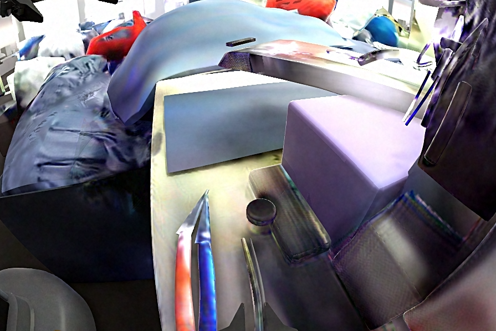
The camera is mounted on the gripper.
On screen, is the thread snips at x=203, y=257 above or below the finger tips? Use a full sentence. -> The thread snips at x=203, y=257 appears above the finger tips in the picture.
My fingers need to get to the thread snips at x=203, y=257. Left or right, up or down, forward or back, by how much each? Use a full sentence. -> My fingers reach the thread snips at x=203, y=257 once I move 32 millimeters to the left, 17 millimeters up and 30 millimeters forward.
